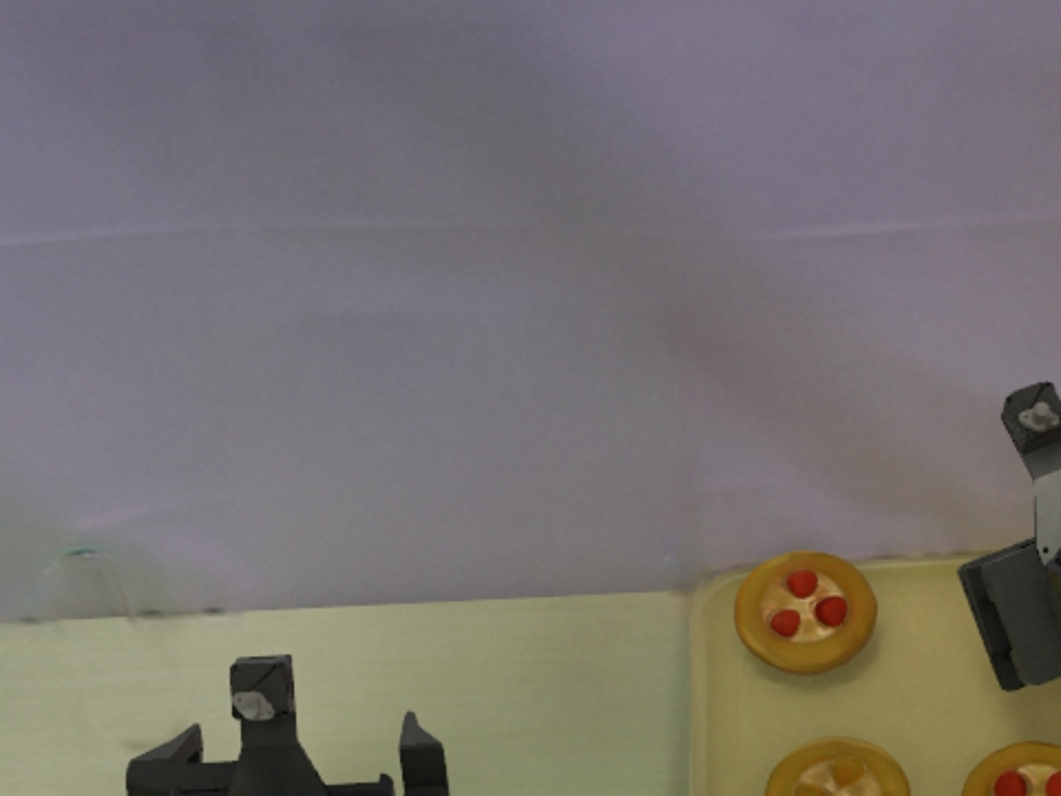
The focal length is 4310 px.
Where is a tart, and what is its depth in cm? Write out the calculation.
Pixel: (812, 606)
Edges: (743, 643), (867, 581)
Apparent size = sqrt((867 - 743)^2 + (643 - 581)^2) = 139 px
Actual size ≈ 7.3 cm
Depth = focal length * actual size / apparent size = 4310 * 7.3 / 139 = 226.4 cm
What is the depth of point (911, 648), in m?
2.225
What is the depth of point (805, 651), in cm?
219.4
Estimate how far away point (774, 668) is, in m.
2.222
